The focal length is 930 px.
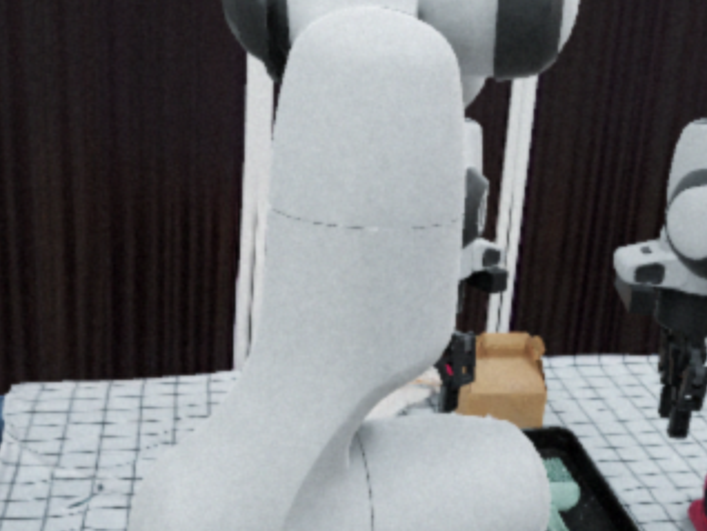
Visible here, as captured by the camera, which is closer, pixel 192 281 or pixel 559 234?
pixel 192 281

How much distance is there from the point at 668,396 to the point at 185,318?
3.166 feet

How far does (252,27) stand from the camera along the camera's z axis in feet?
1.792

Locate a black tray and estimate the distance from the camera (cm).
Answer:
[610, 527], 114.7 cm

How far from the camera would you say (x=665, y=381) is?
1.023 m

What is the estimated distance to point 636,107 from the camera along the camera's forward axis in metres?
1.781

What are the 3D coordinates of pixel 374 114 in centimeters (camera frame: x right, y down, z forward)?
(1.1, -7.6, 46.5)

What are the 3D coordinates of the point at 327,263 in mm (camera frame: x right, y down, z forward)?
(-12, -1, 485)

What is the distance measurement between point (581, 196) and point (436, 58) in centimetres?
141.3

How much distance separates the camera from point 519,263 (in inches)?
72.90

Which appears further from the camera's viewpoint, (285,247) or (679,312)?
(679,312)

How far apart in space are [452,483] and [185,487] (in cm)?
15.0

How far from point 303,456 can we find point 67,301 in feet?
4.353

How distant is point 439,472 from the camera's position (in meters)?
0.549

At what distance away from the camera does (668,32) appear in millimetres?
1739

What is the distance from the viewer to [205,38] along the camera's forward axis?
155.8 centimetres

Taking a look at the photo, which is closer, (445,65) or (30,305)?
(445,65)

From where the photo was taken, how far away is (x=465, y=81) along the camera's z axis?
2.314ft
